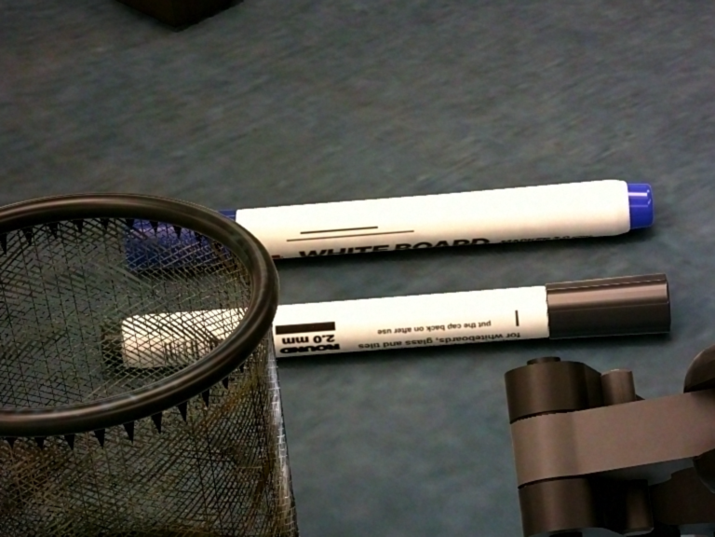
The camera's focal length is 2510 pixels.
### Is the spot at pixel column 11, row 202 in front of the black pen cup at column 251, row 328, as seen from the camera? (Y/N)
N.

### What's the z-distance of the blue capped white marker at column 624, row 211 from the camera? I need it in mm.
703

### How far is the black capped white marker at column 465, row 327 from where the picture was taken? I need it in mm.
664

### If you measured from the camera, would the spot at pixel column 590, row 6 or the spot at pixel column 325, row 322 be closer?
spot at pixel column 325, row 322

